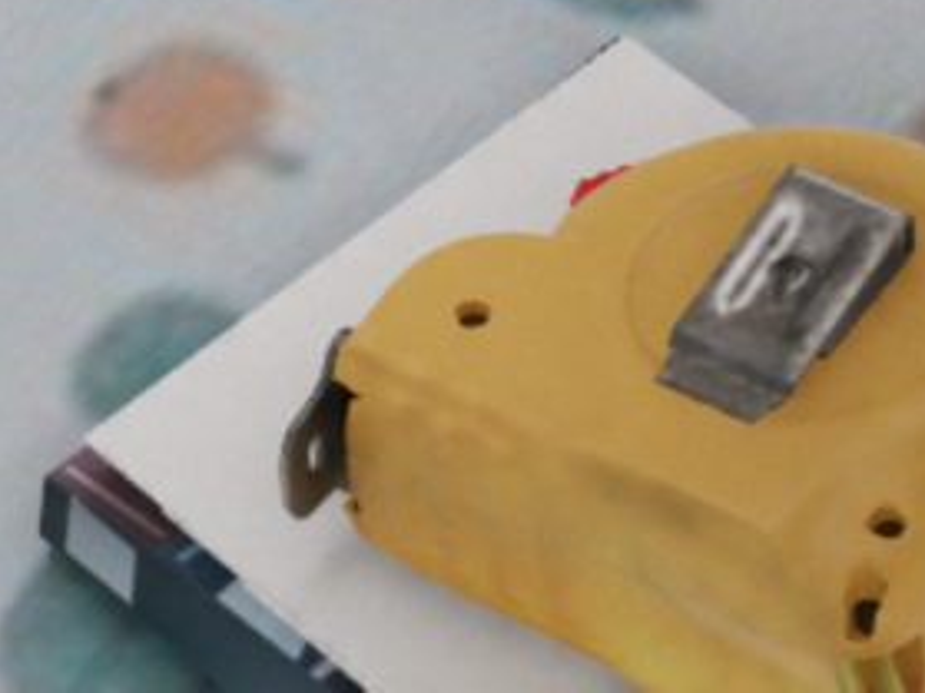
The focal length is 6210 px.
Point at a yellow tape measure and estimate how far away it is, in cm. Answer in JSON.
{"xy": [850, 502], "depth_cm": 67.5}
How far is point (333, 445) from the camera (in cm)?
70.5
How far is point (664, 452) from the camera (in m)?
0.679
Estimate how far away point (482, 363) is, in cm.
68.9
